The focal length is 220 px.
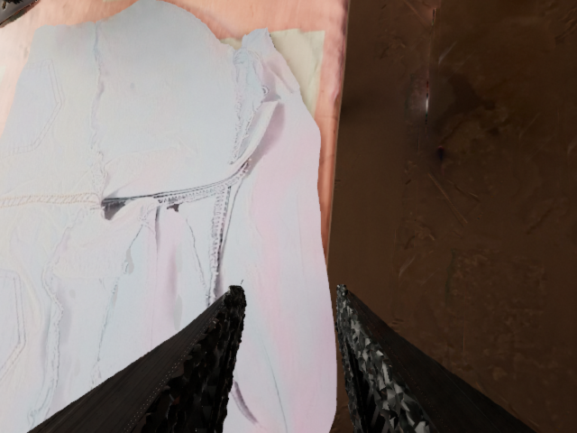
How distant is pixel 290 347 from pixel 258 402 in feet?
0.133

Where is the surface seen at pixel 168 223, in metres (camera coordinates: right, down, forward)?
(-0.097, 0.005, 0.178)

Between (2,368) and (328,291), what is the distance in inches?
11.53

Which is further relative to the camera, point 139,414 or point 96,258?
point 96,258

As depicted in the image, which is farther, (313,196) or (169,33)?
(169,33)

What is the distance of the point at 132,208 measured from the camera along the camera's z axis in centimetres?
18.8

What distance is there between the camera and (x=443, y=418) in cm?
3.6

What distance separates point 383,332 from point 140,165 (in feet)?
0.707

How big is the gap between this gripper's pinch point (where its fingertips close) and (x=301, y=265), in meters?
0.051

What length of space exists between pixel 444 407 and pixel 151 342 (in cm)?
19.0

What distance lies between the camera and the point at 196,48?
0.642 ft

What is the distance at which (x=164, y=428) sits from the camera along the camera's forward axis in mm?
40

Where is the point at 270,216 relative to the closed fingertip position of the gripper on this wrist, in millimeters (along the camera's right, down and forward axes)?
(-14, -36, 60)

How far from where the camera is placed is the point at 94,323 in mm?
177

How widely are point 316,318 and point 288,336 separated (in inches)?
0.88

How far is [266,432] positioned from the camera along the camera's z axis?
137 millimetres

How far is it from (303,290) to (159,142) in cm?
16.9

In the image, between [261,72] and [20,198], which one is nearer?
[261,72]

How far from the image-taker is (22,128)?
238 mm

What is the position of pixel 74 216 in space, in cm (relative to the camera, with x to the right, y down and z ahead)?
(-19.1, 0.0, 19.8)

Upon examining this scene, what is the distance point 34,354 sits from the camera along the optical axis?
0.187m

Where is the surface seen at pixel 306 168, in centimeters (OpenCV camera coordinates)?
(1.3, -3.4, 15.6)

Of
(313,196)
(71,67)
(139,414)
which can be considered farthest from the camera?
(71,67)

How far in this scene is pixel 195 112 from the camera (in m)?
0.185

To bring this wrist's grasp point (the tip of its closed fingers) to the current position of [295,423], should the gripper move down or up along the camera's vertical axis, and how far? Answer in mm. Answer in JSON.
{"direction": "down", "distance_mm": 90}

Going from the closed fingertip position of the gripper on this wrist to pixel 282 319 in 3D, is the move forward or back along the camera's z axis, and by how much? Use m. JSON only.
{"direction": "forward", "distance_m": 0.048}

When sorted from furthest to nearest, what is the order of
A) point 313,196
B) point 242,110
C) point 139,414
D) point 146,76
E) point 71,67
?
point 71,67, point 146,76, point 242,110, point 313,196, point 139,414
